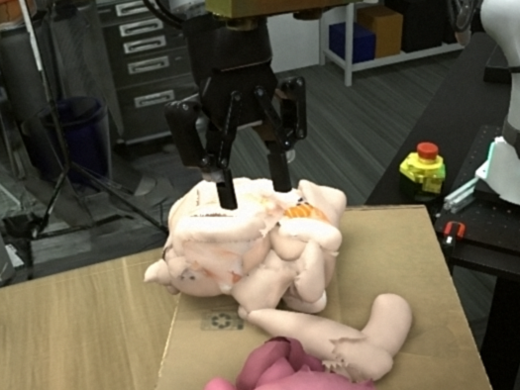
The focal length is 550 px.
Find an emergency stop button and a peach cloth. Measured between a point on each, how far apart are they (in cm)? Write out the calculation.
Emergency stop button: at (421, 182), depth ≈ 111.8 cm
Peach cloth: at (254, 247), depth ≈ 63.4 cm
Difference in the image plane ≈ 39.4 cm
Depth difference = 111.8 − 63.4 = 48.4 cm
Straight-line distance = √(difference in the image plane² + depth difference²) = √(39.4² + 48.4²) = 62.4 cm
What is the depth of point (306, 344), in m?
0.583
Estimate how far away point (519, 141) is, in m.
0.974
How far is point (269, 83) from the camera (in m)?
0.496
